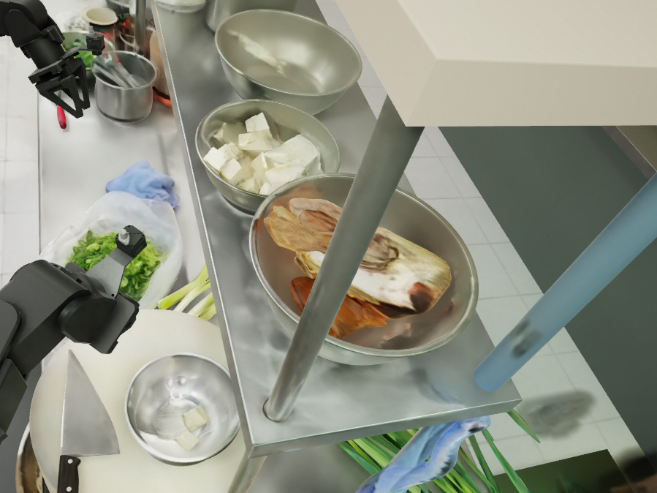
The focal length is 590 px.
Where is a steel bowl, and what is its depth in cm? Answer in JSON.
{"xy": [273, 65], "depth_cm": 93.7}
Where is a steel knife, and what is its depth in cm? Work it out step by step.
Pixel: (96, 438)
Edges: (61, 442), (119, 447)
Size in pixels = sqrt((119 - 61)^2 + (447 - 442)^2) = 58 px
Actual size: about 8.2 cm
Depth = focal length * actual size / size in pixels = 590 * 8.2 / 58 = 83.4 cm
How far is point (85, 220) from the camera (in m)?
1.23
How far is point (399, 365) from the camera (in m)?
0.64
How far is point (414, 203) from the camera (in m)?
0.66
